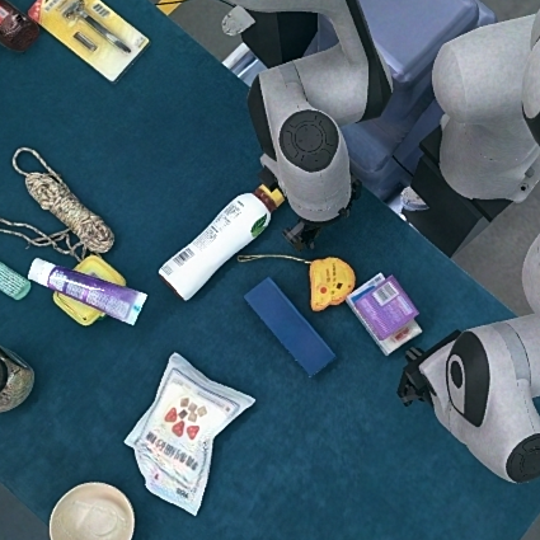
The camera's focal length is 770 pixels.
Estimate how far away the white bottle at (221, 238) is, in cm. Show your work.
Actual size ≈ 20.2 cm
Endpoints: (171, 287), (268, 195)
Size in pixels = √((268 - 171)² + (287 - 195)²) = 134 px
Depth = focal length × actual size / size in pixels = 770 × 20.2 / 134 = 116.1 cm
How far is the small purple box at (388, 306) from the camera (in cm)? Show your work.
Actual size ≈ 7.1 cm
Endpoints: (367, 322), (406, 294)
Size in pixels = √((406 - 367)² + (322 - 294)²) = 48 px
Depth = focal length × actual size / size in pixels = 770 × 7.1 / 48 = 113.9 cm
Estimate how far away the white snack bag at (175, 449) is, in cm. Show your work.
Actual size ≈ 18.3 cm
Endpoints: (152, 492), (213, 381)
Size in pixels = √((213 - 152)² + (492 - 381)²) = 127 px
Depth = focal length × actual size / size in pixels = 770 × 18.3 / 127 = 111.0 cm
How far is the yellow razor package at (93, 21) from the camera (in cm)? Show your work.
Actual size ≈ 9.4 cm
Endpoints: (71, 49), (106, 6)
Size in pixels = √((106 - 71)² + (49 - 6)²) = 55 px
Depth = focal length × actual size / size in pixels = 770 × 9.4 / 55 = 131.6 cm
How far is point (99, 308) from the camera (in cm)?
110.1
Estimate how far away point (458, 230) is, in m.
1.357
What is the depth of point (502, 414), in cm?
85.6
